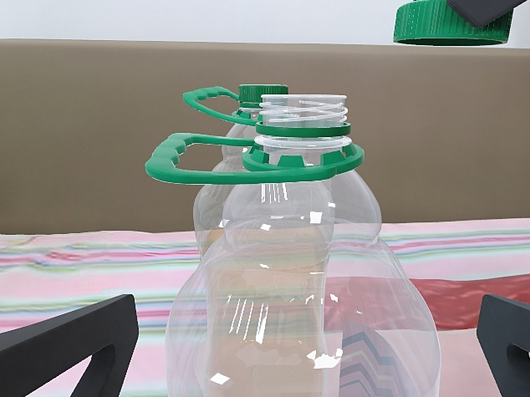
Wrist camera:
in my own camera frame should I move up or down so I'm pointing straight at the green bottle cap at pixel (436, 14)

Up

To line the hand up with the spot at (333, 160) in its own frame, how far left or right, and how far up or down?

Right by 1.1 cm, up by 3.5 cm

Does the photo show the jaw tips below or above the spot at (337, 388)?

Above

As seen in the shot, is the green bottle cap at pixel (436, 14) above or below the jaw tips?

Above

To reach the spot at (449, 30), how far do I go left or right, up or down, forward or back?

Right by 4.7 cm, up by 7.9 cm, forward by 4.1 cm

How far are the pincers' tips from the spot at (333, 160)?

5.9 cm

